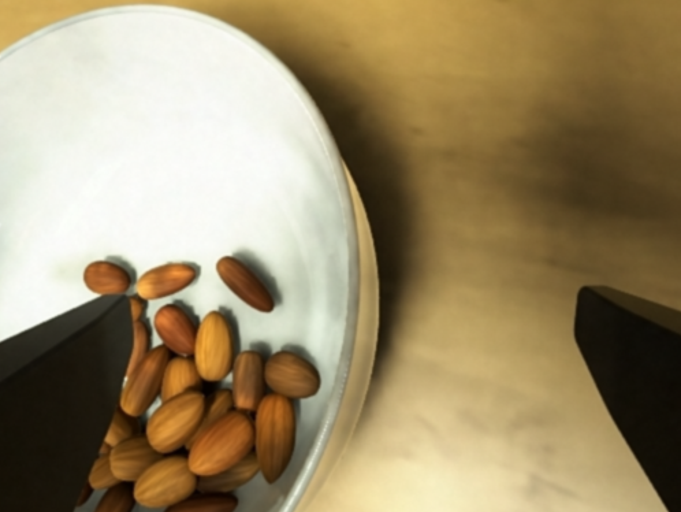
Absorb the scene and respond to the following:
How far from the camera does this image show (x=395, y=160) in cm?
21.3

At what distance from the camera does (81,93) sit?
0.213 meters

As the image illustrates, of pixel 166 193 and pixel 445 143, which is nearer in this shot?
pixel 445 143

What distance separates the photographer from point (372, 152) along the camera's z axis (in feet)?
0.709

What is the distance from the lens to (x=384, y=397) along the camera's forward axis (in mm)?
199

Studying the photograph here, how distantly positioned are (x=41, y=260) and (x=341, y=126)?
13.3 cm

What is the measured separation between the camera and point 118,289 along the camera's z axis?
22.2 centimetres

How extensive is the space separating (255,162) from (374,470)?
11.1 cm

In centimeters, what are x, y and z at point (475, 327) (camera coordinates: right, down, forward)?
(4.2, 2.1, 19.5)

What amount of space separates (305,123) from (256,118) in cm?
3.9

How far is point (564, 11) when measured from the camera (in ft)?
0.672

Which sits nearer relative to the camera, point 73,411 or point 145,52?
point 73,411

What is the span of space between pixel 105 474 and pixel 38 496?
0.455ft

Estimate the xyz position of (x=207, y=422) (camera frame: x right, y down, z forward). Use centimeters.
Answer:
(-4.4, 5.2, 19.9)

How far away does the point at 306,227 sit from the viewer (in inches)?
8.18

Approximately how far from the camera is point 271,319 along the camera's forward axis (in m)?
0.209

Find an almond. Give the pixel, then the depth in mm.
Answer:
(216, 367), 202 mm
